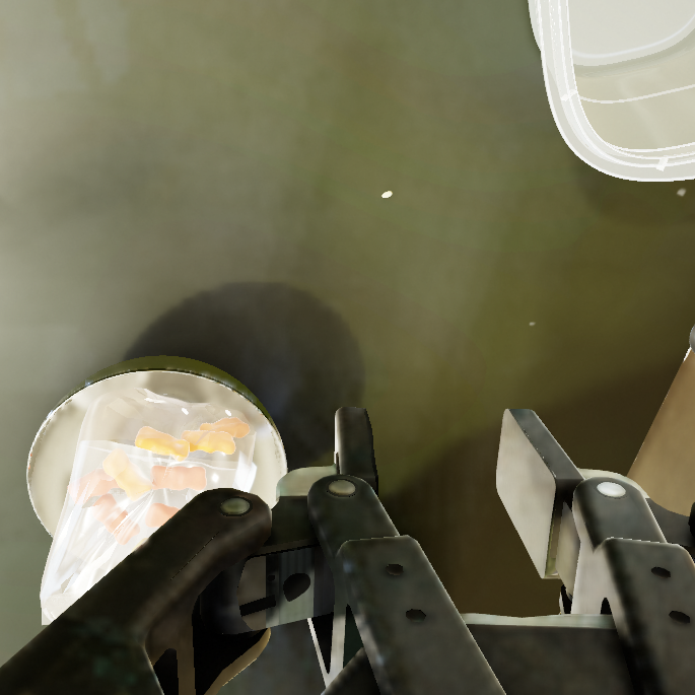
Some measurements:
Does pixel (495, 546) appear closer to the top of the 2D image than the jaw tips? No
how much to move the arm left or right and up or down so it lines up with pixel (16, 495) Left: 19.8 cm / down: 12.8 cm
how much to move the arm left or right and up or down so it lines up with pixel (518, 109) Right: 7.5 cm / up: 8.1 cm
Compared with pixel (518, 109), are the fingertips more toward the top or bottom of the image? Bottom
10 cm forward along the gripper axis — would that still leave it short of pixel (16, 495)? Yes
